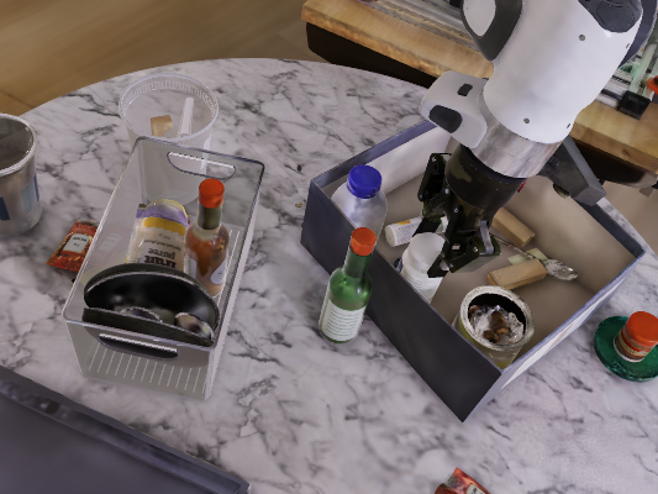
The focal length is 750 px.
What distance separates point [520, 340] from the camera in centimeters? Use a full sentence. The camera's distance to point [520, 340] comes out to 84.8 cm.
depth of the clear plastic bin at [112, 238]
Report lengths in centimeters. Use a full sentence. From the viewpoint of this photo, the clear plastic bin at [112, 238] is 83.7 cm away.
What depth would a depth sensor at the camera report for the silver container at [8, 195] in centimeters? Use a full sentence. The silver container at [8, 195] has a depth from the camera of 84.9 cm.
